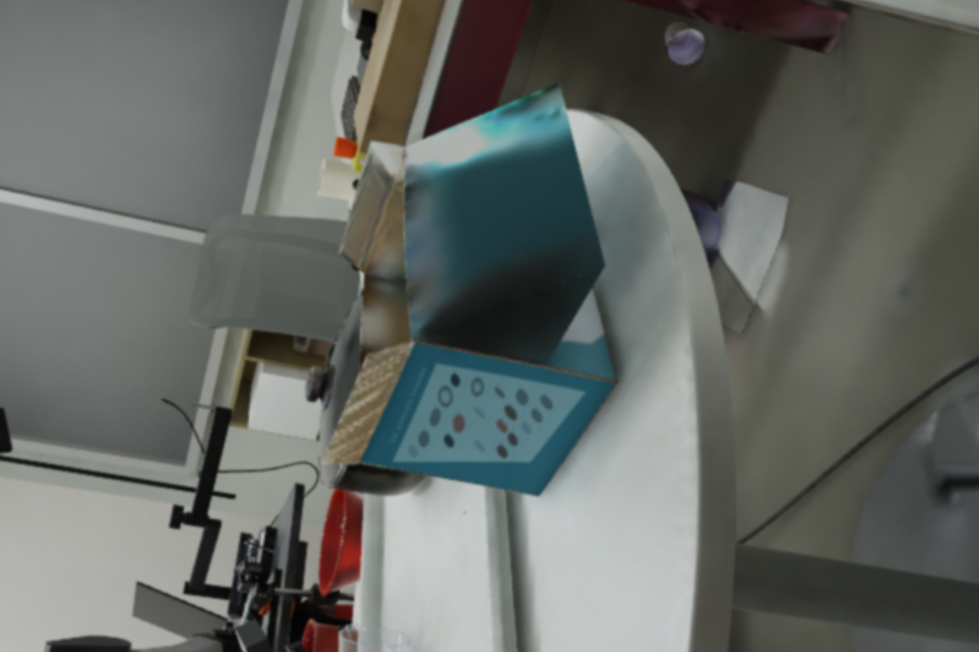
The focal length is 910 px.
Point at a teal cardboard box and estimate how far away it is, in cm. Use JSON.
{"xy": [440, 311], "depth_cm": 64.4}
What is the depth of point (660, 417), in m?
0.610
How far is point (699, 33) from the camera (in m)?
2.231
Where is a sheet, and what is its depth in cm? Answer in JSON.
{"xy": [742, 276], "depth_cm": 186.7}
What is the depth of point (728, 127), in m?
2.047
